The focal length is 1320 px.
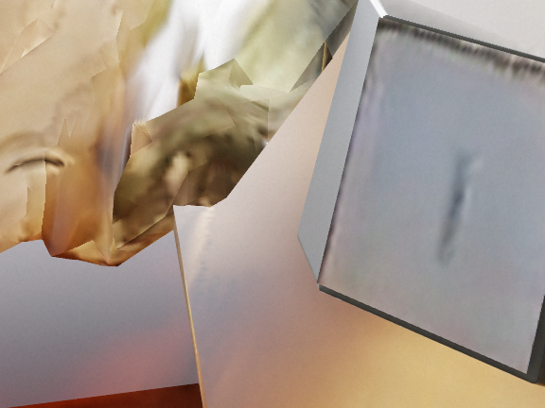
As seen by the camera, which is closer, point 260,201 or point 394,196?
point 394,196

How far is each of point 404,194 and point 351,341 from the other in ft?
0.125

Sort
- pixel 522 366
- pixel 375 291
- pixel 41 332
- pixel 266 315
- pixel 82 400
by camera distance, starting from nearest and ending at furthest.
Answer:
1. pixel 522 366
2. pixel 375 291
3. pixel 266 315
4. pixel 82 400
5. pixel 41 332

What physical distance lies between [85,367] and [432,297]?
108mm

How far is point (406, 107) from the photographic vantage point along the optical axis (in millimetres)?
274

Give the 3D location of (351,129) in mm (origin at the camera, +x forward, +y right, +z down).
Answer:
(286, 17, -16)

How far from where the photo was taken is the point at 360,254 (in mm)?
273

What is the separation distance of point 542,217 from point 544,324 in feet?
0.067

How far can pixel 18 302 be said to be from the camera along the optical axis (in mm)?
356

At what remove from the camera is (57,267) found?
0.370 metres

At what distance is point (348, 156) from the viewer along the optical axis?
0.279 metres

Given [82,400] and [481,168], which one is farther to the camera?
[82,400]

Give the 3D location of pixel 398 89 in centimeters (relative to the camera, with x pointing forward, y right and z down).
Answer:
(27.6, 2.7, -2.4)

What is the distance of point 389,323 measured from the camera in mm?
293

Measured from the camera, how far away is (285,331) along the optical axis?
29.2 centimetres

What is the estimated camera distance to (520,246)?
0.253 metres

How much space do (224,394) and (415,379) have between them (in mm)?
40
